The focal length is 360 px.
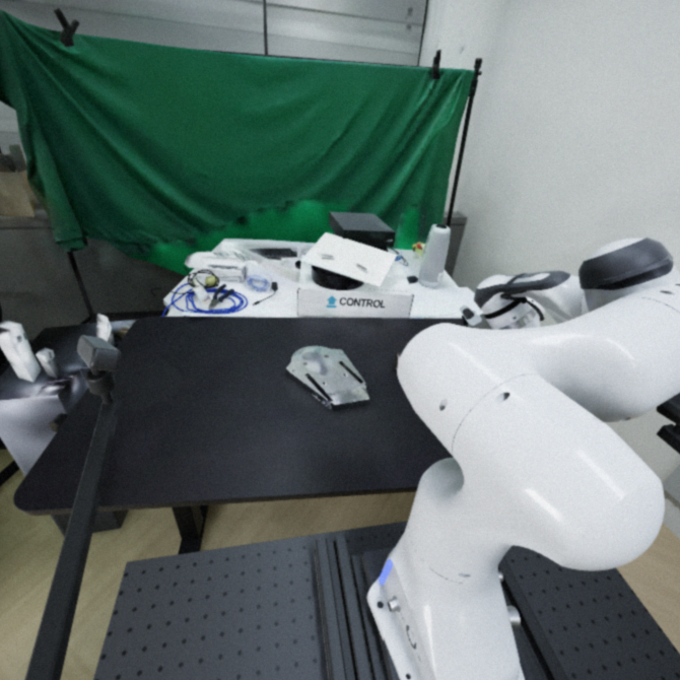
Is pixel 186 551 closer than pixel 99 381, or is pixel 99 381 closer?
pixel 99 381

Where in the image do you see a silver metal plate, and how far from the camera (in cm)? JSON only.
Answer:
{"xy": [341, 376], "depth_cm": 101.2}

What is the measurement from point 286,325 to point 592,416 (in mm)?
1049

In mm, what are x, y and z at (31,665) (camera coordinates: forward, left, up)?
(335, 278, -294)

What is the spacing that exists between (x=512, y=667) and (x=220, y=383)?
0.81m

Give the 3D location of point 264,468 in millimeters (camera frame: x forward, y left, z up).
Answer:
(776, 160, -272)

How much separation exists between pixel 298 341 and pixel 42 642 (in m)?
0.89

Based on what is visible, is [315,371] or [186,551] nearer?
[315,371]

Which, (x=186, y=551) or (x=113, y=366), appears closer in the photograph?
(x=113, y=366)

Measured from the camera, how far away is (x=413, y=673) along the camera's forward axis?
43.8 cm

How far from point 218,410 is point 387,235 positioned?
3.049 feet

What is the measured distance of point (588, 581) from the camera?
2.026 ft

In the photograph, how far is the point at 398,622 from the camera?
47.7cm

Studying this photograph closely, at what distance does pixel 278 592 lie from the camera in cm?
57.4

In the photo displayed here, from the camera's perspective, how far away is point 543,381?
1.032 ft

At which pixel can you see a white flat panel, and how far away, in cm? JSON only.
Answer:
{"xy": [337, 257], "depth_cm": 133.6}

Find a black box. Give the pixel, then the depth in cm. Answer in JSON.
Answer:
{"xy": [382, 236], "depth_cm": 143.7}

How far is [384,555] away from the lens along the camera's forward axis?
552mm

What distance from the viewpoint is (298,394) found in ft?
3.19

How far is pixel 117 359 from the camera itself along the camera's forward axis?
0.50 meters
